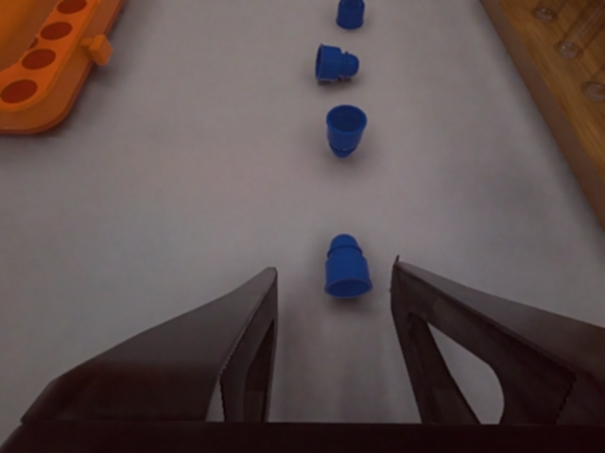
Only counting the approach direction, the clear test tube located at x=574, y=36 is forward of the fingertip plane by 8.7 centimeters.
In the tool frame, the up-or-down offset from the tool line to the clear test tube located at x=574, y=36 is 7.7 centimeters up.
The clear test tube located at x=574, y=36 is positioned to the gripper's right.
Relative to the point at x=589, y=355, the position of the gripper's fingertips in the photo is higher.
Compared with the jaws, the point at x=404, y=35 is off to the right.
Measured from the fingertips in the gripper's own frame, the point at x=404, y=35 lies 4.7 centimeters right, 8.0 centimeters up and 12.9 centimeters forward.
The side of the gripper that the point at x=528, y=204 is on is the right.
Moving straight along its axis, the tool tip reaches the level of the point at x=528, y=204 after 3.8 centimeters.
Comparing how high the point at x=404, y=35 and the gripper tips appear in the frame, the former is higher.
